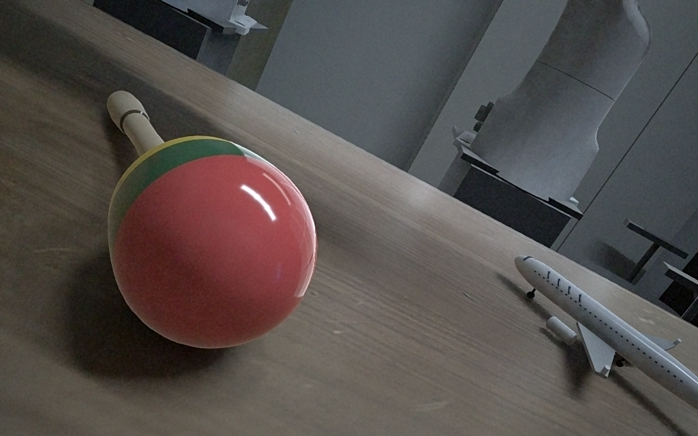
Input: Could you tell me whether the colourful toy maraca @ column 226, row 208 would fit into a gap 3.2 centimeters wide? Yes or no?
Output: No
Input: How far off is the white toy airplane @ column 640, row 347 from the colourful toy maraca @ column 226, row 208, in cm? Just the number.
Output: 24.1
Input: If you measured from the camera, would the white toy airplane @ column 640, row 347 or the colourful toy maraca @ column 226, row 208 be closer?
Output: colourful toy maraca
